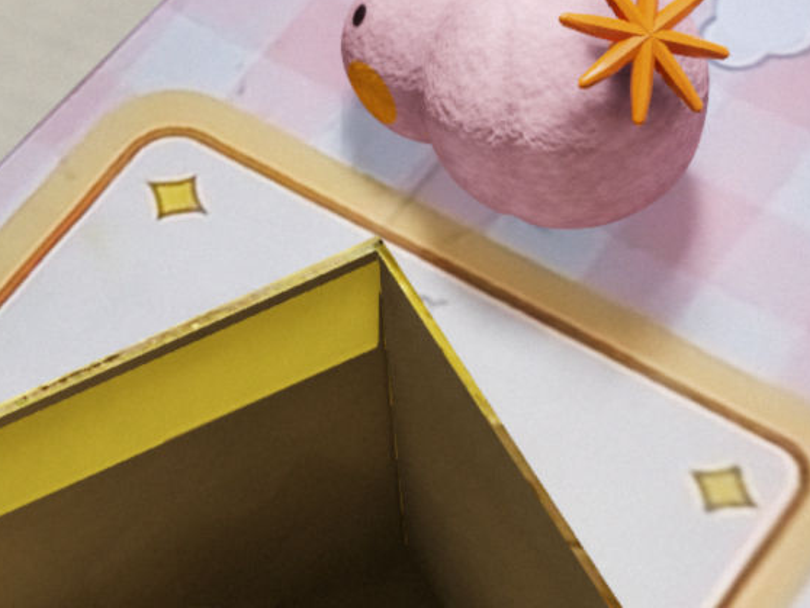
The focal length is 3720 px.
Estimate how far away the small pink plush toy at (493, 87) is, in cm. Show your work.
True span ≈ 8.8 cm
Edges: (351, 87), (709, 87)
Span in the image = 709 - 351 = 358 px
Depth = focal length × true span / span in the image = 3720 × 8.8 / 358 = 91.4 cm
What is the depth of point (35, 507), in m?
0.751
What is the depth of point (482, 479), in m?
0.739
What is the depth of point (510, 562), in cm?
74.6
